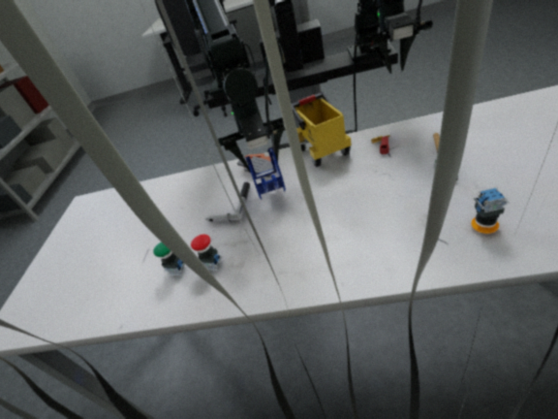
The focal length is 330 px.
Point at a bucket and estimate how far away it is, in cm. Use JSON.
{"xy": [326, 124], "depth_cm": 77.3}
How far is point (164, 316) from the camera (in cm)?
63.3
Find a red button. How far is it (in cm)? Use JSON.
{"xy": [204, 251], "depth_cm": 65.0}
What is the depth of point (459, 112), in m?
0.301
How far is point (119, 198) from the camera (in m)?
1.003
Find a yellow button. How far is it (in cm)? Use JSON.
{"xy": [487, 208], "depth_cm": 54.2}
